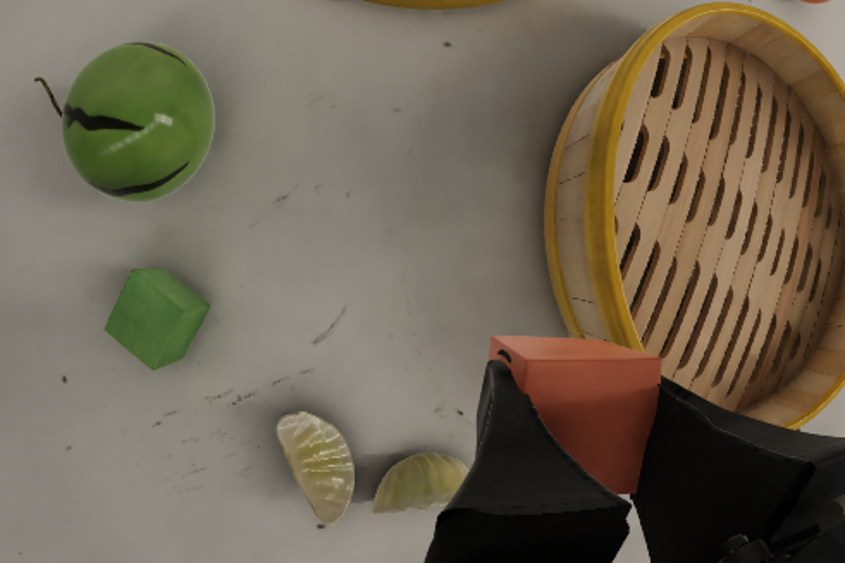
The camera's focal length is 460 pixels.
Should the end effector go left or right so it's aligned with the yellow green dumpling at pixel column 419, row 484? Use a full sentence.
Compared with the jaws, the yellow green dumpling at pixel column 419, row 484 is off to the left.
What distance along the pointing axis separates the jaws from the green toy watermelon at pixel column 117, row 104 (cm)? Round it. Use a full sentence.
Projected onto the approach axis, the distance from the fingertips to the green toy watermelon at pixel column 117, row 104 comes to 6 cm.
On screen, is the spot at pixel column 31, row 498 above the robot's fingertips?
No.
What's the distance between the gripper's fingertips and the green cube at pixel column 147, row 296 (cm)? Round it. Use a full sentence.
From the end effector fingertips to the green cube at pixel column 147, row 296 it is 17 cm.
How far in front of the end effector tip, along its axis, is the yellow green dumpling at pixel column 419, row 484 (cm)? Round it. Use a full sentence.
The yellow green dumpling at pixel column 419, row 484 lies ahead of the gripper tips, along the gripper axis, by 6 cm.
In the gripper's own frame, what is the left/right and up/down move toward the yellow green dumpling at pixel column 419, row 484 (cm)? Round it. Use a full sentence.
The sideways and vertical offset from the gripper's axis to the yellow green dumpling at pixel column 419, row 484 is 3 cm to the left and 9 cm down.
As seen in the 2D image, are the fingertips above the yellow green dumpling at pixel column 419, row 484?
Yes.
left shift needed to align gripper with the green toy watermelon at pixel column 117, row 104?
yes
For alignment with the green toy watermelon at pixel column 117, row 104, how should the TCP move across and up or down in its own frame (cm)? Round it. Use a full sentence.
The sideways and vertical offset from the gripper's axis to the green toy watermelon at pixel column 117, row 104 is 15 cm to the left and 8 cm up.
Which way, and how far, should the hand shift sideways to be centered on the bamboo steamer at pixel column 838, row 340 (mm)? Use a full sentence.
The lateral move that lines the hand up with the bamboo steamer at pixel column 838, row 340 is 219 mm to the right.
